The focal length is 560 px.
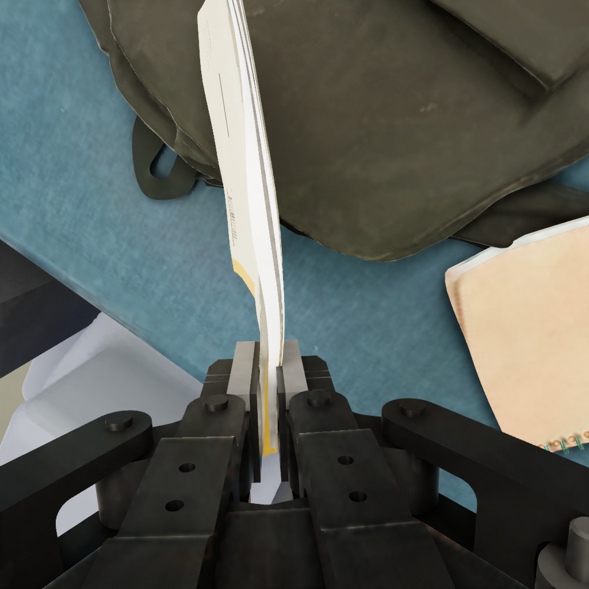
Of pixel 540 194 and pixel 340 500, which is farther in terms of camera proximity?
pixel 540 194

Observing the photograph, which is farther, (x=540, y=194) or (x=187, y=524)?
(x=540, y=194)

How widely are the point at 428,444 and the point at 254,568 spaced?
4.1cm

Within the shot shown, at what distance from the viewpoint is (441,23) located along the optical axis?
31.8 cm

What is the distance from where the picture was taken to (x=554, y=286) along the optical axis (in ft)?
1.152

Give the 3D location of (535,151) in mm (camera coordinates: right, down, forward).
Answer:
(132, -78, 304)

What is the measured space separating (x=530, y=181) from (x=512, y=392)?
0.148 metres

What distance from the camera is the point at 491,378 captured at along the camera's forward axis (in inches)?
15.08

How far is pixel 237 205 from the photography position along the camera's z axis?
0.951 feet

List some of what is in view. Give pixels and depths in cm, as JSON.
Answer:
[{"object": "white paper booklet", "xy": [224, 87], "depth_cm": 26.3}]

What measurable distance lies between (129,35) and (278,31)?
0.284ft

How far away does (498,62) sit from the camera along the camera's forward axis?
12.19 inches

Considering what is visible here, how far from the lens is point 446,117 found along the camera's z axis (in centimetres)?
31.3

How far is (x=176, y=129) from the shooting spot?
0.350 m

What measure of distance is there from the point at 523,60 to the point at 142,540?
11.73 inches

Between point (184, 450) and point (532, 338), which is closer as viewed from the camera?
point (184, 450)

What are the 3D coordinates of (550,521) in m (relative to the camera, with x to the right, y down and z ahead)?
(0.038, 0.034, 0.083)

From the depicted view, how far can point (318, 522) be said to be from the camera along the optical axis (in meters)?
0.071
